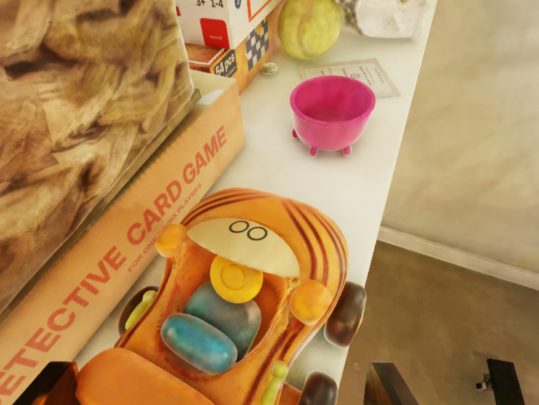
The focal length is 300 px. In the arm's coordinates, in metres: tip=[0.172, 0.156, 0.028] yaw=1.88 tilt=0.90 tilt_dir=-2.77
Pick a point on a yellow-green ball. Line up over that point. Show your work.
Yellow-green ball: at (320, 30)
Where the gripper would land: (229, 356)
Error right in the picture ≈ 0.070 m
Error up in the picture ≈ 0.262 m
Picture right, in the arm's axes = (cos(yaw), sin(yaw)) = (cos(1.88), sin(1.88)) = (-0.304, 0.953)
Picture up, in the arm's axes = (-sin(yaw), cos(yaw)) = (-0.953, -0.304)
Move = error right × picture right + error up × picture up = 0.070 × (-0.304, 0.953) + 0.262 × (-0.953, -0.304) = (-0.271, -0.013) m
New position = tip + move = (0.172, 0.156) + (-0.271, -0.013) = (-0.099, 0.143) m
Length of the move = √((-0.271)² + (-0.013)²) = 0.271 m
Lined up before moving (within 0.02 m)? 0.271 ≥ 0.02, so no
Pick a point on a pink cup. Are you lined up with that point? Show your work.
Pink cup: at (341, 104)
Where the gripper would land: (229, 356)
Error right in the picture ≈ 0.076 m
Error up in the picture ≈ 0.183 m
Picture right, in the arm's axes = (cos(yaw), sin(yaw)) = (cos(1.88), sin(1.88)) = (-0.304, 0.953)
Picture up, in the arm's axes = (-sin(yaw), cos(yaw)) = (-0.953, -0.304)
Move = error right × picture right + error up × picture up = 0.076 × (-0.304, 0.953) + 0.183 × (-0.953, -0.304) = (-0.198, 0.017) m
New position = tip + move = (0.172, 0.156) + (-0.198, 0.017) = (-0.026, 0.173) m
Length of the move = √((-0.198)² + 0.017²) = 0.199 m
Lined up (within 0.02 m)? 0.199 ≥ 0.02, so no
